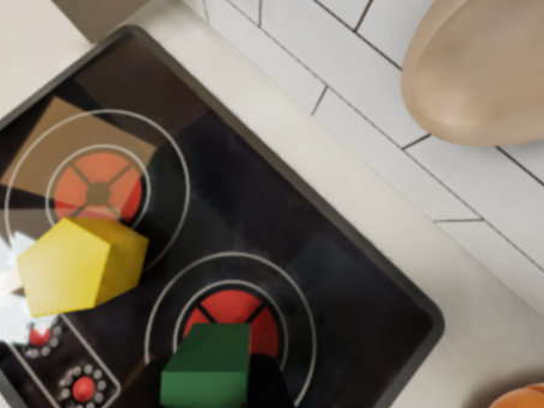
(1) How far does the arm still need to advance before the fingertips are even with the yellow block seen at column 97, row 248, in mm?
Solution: 7 mm
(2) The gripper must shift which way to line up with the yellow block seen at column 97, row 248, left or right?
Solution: left
